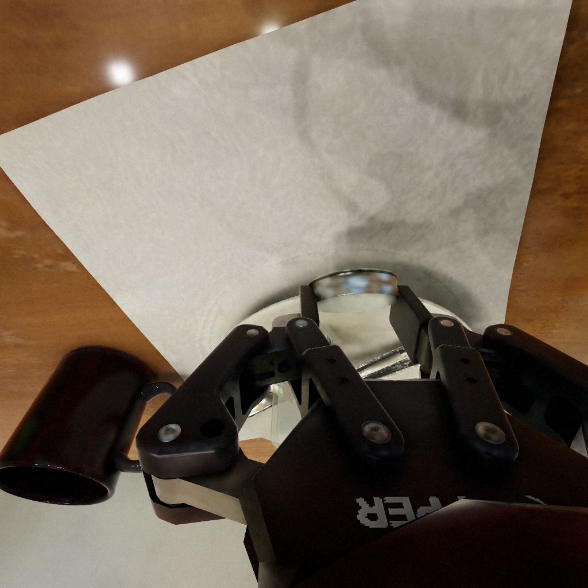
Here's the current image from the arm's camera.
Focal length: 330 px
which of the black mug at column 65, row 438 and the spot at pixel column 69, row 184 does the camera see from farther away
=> The black mug at column 65, row 438
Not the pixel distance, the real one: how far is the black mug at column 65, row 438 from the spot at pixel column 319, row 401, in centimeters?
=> 22.0 cm
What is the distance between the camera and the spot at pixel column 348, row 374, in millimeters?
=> 92 mm
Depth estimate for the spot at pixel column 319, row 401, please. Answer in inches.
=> 3.7 in
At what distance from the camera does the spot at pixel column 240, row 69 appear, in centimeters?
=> 15.2 cm
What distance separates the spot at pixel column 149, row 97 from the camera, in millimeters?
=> 160 mm
